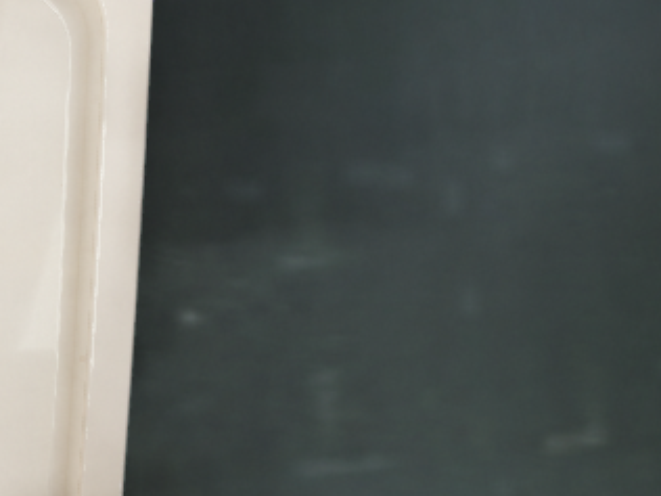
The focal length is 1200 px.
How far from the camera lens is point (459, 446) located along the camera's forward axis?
243mm

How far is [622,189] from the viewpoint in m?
0.24

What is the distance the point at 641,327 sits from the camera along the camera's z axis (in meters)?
0.24

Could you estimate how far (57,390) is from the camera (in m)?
0.19

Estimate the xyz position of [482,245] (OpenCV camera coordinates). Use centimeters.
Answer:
(2.7, 0.0, 23.5)

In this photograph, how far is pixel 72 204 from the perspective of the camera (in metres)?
0.18

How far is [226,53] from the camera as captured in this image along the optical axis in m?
0.22

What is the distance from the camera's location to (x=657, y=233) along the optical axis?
0.24m

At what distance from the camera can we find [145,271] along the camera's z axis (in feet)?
0.73

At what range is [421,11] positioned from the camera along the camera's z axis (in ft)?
0.73
